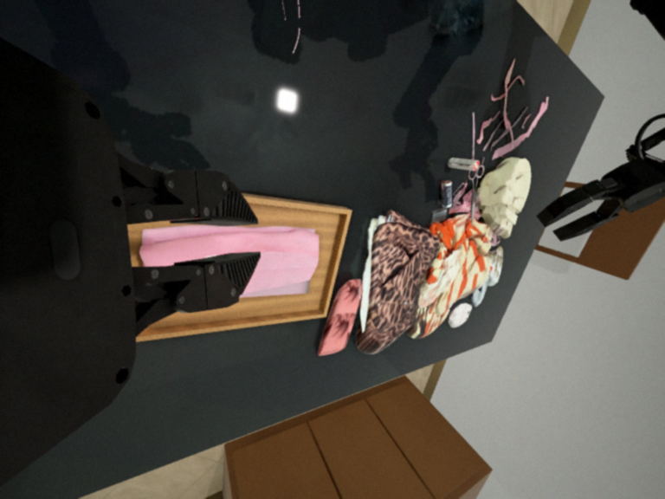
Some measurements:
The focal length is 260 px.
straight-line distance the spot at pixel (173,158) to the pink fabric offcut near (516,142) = 75 cm.
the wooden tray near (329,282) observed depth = 49 cm.
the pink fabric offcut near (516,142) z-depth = 64 cm.
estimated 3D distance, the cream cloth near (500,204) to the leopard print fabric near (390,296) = 40 cm.
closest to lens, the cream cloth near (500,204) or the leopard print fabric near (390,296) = The leopard print fabric.
